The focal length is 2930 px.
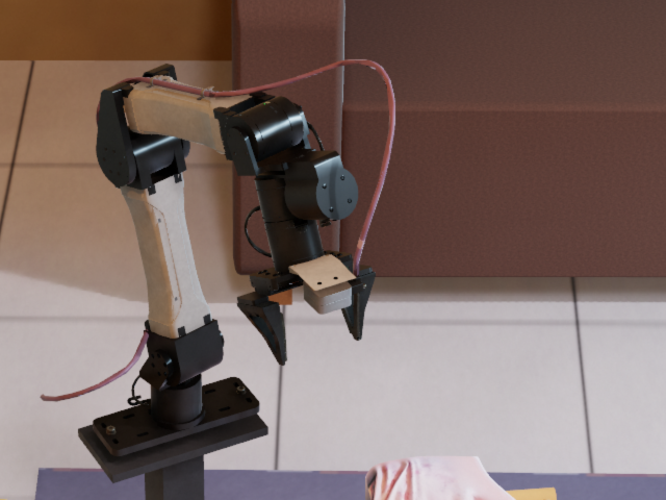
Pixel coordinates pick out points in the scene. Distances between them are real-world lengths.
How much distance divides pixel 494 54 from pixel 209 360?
150.0cm

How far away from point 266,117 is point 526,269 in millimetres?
1782

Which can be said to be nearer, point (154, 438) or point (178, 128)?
point (178, 128)

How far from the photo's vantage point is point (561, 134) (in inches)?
187.05

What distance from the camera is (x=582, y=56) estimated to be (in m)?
4.86

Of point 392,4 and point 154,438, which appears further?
point 392,4

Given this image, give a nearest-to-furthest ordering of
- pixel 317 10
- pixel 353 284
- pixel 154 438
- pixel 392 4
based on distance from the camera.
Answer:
pixel 353 284
pixel 154 438
pixel 317 10
pixel 392 4

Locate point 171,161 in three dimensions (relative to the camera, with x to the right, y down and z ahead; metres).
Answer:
(-0.188, -0.102, 3.404)

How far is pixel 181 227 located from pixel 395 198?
55.75 inches

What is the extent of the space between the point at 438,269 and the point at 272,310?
1.74 metres

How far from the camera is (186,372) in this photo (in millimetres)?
3470

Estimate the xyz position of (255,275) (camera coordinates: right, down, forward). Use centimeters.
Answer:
(-8.5, 2.8, 322.2)

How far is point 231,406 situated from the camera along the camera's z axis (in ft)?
11.76

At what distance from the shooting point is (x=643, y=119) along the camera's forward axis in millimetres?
4737

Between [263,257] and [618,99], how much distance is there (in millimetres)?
641

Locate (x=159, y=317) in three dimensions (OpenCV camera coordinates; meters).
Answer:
(-0.205, 0.079, 3.462)

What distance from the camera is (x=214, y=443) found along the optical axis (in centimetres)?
357.4

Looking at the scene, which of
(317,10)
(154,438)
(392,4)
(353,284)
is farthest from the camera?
(392,4)

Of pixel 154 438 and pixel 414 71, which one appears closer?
pixel 154 438

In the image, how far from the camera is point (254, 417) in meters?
3.62

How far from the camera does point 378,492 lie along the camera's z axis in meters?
3.47

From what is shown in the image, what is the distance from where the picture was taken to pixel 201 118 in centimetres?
323.4

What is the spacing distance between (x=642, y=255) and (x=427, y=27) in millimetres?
526
